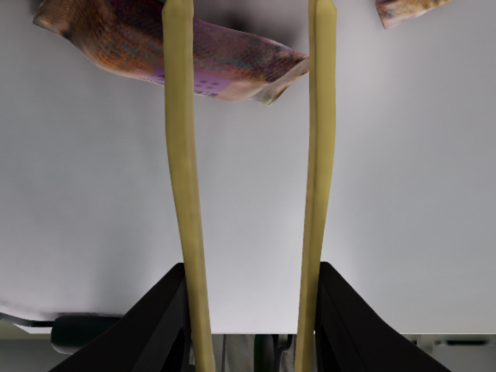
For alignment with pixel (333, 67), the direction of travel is right.
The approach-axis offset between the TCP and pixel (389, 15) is 0.073 m.
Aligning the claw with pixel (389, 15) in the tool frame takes 0.043 m to the right and 0.046 m up.
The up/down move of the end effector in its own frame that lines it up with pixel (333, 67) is 0.051 m up.
